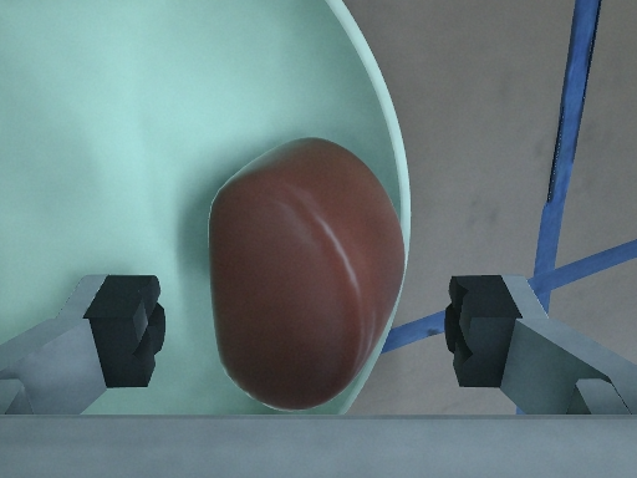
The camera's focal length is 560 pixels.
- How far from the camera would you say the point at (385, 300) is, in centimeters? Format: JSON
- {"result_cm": 12.1}
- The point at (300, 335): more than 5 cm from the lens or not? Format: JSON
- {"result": true}
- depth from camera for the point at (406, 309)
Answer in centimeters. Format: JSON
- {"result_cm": 20.0}
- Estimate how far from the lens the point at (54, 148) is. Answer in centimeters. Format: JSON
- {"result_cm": 12.3}
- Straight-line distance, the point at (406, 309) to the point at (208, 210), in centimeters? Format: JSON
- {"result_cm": 8.8}
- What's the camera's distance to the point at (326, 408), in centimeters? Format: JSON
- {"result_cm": 17.0}
